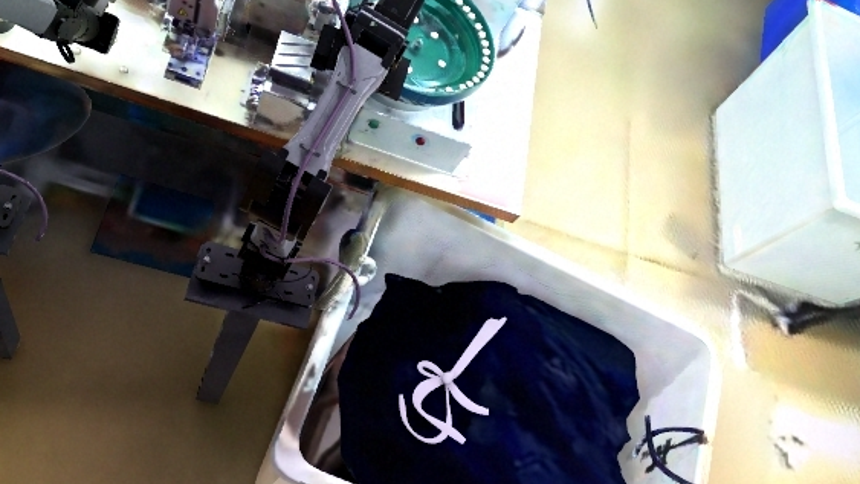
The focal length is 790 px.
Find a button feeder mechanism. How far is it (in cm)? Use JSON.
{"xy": [289, 106], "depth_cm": 144.9}
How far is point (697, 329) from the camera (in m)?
1.926
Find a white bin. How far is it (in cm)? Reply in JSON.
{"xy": [833, 200], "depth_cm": 237.6}
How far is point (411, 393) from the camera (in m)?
1.732
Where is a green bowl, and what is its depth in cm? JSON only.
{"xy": [463, 51], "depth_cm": 154.6}
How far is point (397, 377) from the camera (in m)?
1.735
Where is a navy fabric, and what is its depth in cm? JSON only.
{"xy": [480, 483], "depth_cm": 171.9}
